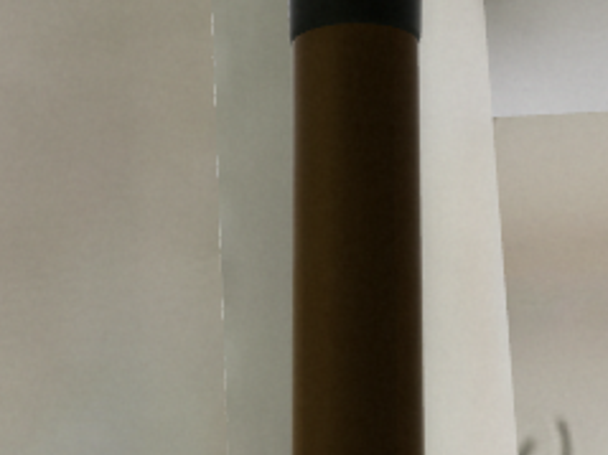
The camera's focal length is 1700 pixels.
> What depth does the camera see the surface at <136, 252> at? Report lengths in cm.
That's 29.5 cm.
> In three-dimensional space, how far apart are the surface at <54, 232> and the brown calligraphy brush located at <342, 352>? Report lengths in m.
Somewhere around 0.212 m.
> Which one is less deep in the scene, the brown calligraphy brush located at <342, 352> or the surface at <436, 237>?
I'd say the brown calligraphy brush located at <342, 352>.
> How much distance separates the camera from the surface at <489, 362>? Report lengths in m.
I'd estimate 0.337 m.
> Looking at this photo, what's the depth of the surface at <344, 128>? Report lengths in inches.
Roughly 3.7 in.
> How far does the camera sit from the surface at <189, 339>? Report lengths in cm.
28.9 cm from the camera.
